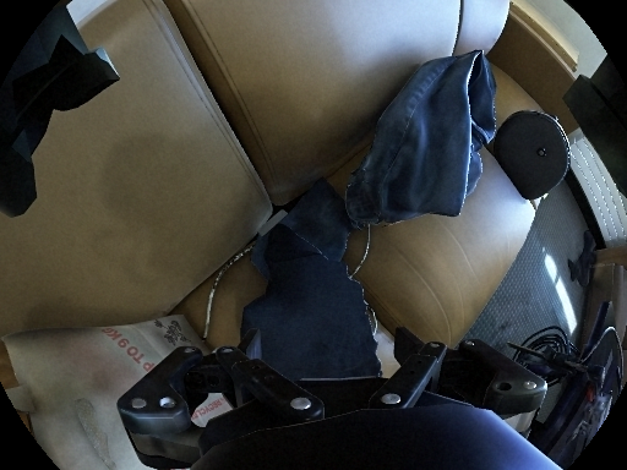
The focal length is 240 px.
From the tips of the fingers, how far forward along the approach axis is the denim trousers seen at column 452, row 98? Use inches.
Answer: 3.9 in.
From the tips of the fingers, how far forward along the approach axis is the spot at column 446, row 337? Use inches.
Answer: 11.1 in.
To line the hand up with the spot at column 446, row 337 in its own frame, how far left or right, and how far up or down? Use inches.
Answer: Right: 10.9 in, down: 5.1 in.
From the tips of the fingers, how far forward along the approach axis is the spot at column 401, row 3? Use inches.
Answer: 1.2 in.
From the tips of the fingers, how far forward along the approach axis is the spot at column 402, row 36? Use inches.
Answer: 3.1 in.
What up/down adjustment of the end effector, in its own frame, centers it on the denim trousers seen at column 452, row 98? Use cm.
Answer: Up: 28.2 cm.
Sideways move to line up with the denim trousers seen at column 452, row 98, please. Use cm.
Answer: Right: 19.7 cm.
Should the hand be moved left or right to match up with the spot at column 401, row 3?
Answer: Right.
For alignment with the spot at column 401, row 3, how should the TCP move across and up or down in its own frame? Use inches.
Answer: Right: 4.7 in, up: 16.3 in.
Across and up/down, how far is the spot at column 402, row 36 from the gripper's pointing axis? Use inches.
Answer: Right: 5.0 in, up: 15.1 in.
